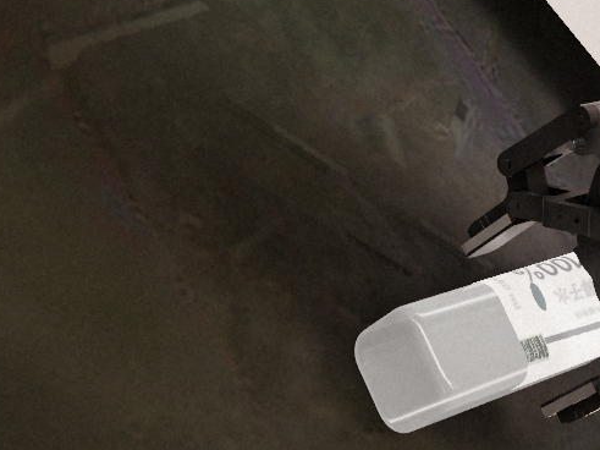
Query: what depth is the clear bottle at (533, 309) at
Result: Close to 0.68 metres.
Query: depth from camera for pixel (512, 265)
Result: Somewhere near 0.76 metres.
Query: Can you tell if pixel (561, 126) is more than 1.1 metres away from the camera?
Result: No
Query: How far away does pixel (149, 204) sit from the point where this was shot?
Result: Looks like 0.66 metres.
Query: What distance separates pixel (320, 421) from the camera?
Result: 0.65 metres or so.
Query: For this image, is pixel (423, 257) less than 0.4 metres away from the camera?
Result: No
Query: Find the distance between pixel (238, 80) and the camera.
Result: About 0.72 metres.
